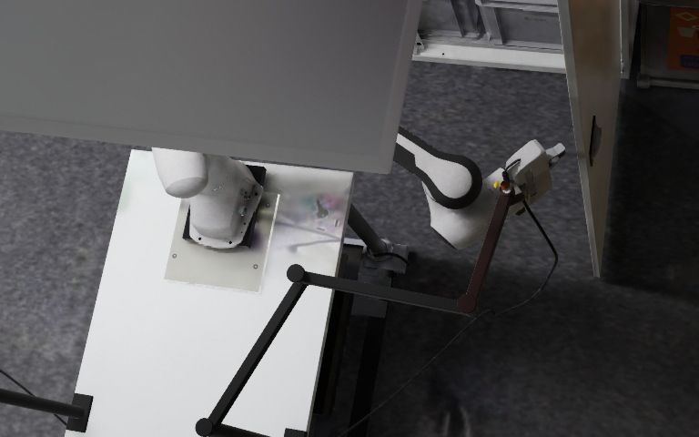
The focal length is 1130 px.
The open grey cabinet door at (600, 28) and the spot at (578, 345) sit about 122 centimeters from each other.
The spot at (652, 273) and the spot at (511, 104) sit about 68 centimeters from each other.
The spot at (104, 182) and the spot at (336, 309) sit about 113 centimeters from each other.
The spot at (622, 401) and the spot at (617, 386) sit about 4 centimeters from each other.
